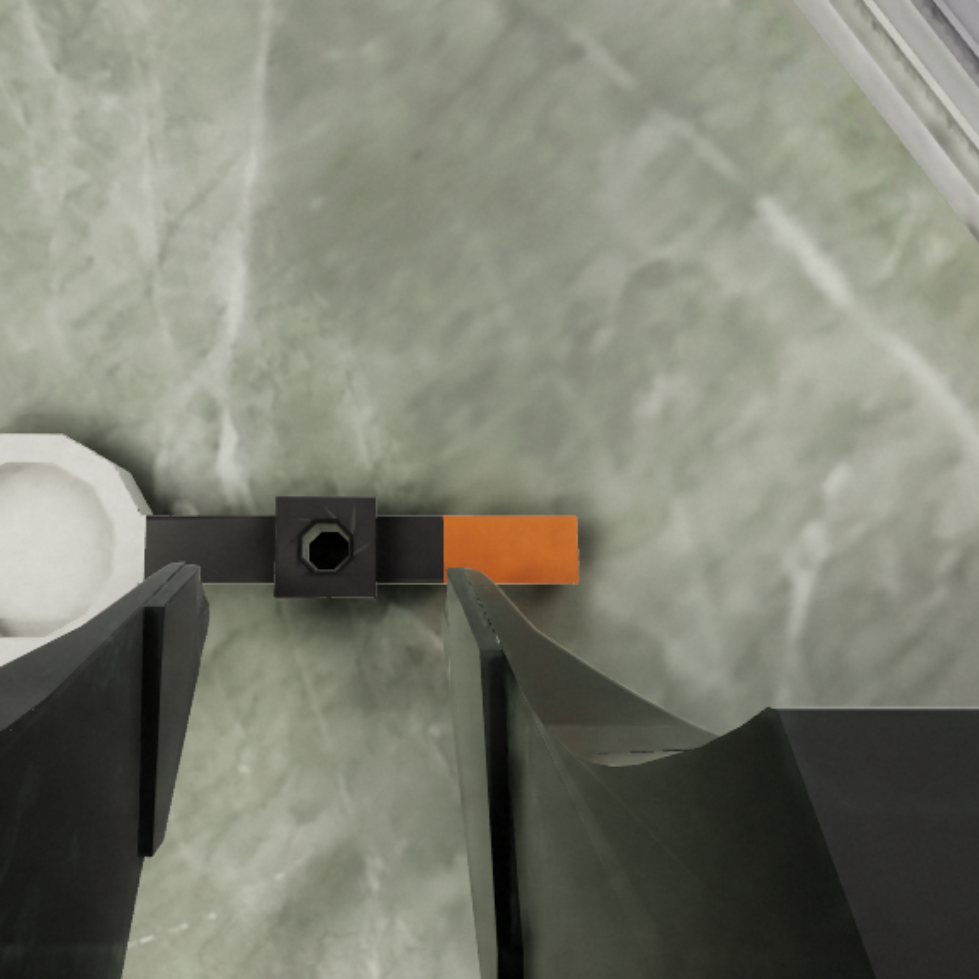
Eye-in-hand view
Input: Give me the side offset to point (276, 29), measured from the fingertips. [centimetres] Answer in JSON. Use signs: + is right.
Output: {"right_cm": -1.7}
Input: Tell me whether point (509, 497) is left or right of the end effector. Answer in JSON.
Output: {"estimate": "right"}
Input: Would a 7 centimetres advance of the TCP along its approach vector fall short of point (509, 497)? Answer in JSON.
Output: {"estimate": false}
